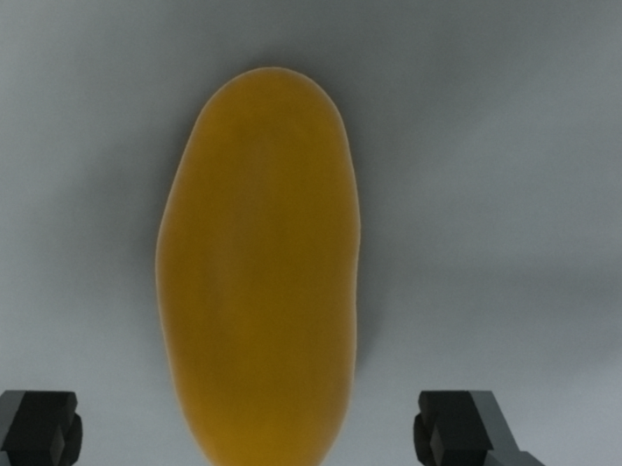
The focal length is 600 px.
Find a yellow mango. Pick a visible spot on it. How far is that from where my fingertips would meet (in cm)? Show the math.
Where the fingertips would meet: at (247, 405), depth: about 13.4 cm
Yellow mango: at (244, 276), depth: about 13.7 cm
Ahead = object depth - fingertip depth = 13.7 - 13.4 = 0.3 cm
Right of the fingertips: about -0.1 cm
Down from the fingertips: about -2.9 cm
Straight-line distance = sqrt(ahead^2 + right^2 + down^2) = sqrt(0.3^2 + (-0.1)^2 + (-2.9)^2) = 2.9 cm
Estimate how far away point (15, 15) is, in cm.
14.9
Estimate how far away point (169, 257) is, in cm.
14.3
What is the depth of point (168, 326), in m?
0.153
